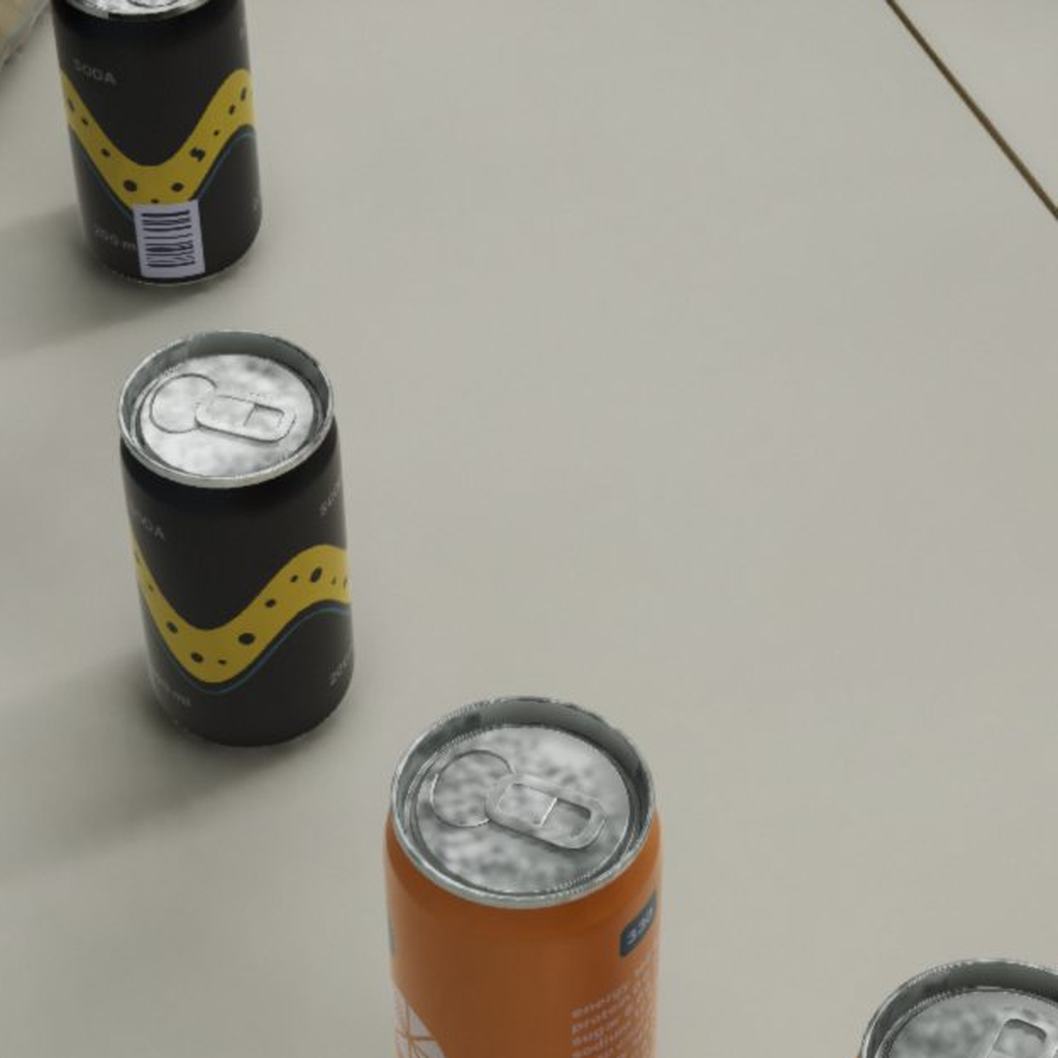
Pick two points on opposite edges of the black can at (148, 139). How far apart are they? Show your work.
True size ≈ 5.3 cm
Endpoints: (69, 146), (255, 130)
Size in pixels = sqrt((255 - 69)^2 + (146 - 130)^2) = 187 px
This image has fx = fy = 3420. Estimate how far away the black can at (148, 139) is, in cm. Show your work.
Depth = focal length * true size / size in pixels = 3420 * 5.3 / 187 = 96.9 cm
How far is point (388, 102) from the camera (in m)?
1.052
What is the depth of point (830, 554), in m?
0.921
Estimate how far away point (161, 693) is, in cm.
87.9
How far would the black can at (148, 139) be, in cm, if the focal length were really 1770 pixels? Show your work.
Depth = focal length * true size / size in pixels = 1770 * 5.3 / 187 = 50.2 cm
